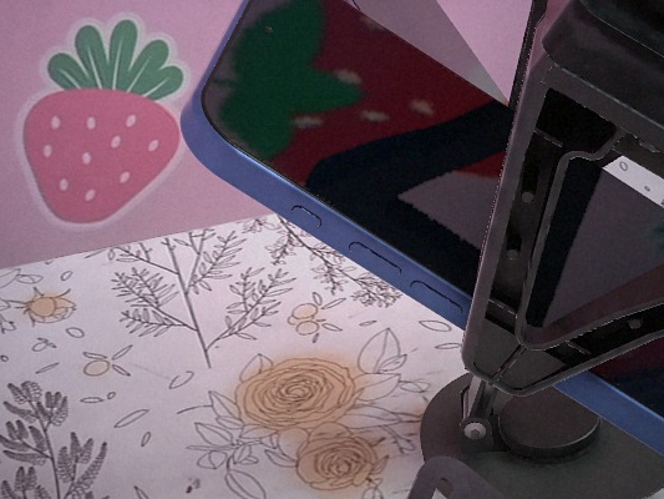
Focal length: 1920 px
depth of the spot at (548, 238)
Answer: about 39.4 cm
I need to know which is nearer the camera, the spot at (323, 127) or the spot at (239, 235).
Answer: the spot at (323, 127)
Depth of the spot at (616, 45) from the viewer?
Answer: about 30.6 cm
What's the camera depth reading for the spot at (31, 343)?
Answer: about 69.9 cm
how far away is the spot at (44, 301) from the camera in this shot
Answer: about 72.1 cm
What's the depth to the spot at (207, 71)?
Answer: about 37.1 cm
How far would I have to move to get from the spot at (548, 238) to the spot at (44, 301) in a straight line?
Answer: about 36.1 cm
